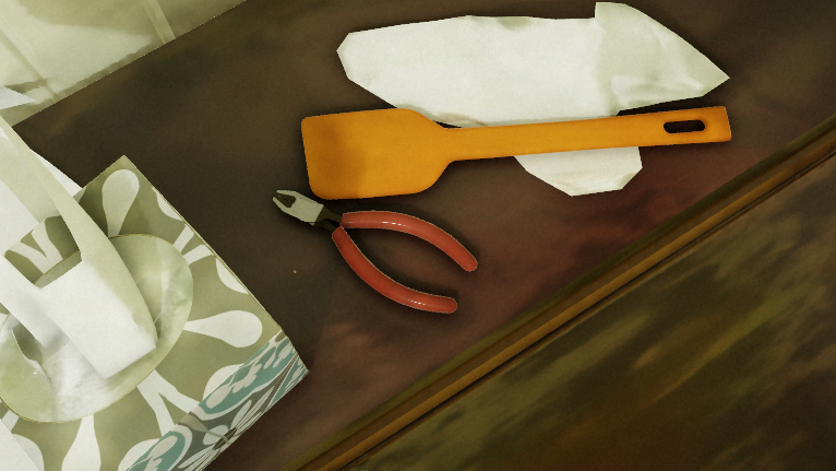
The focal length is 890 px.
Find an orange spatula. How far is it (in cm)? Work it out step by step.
Location: (370, 150)
Endpoints: (305, 159), (727, 121)
Span in pixels = sqrt((727 - 305)^2 + (159 - 121)^2) = 424 px
Physical span ≈ 25.8 cm
Depth = focal length * physical span / span in pixels = 890 * 25.8 / 424 = 54.2 cm
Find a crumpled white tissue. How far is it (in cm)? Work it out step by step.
Location: (488, 71)
Endpoints: (359, 84), (696, 50)
Span in pixels = sqrt((696 - 359)^2 + (84 - 50)^2) = 339 px
Physical span ≈ 21.0 cm
Depth = focal length * physical span / span in pixels = 890 * 21.0 / 339 = 55.1 cm
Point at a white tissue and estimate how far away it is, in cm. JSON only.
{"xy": [90, 310], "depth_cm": 35.3}
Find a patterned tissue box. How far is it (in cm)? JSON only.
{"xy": [152, 400], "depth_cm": 37.0}
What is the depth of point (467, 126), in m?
0.552
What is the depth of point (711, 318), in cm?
55.7
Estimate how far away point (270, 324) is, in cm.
38.0
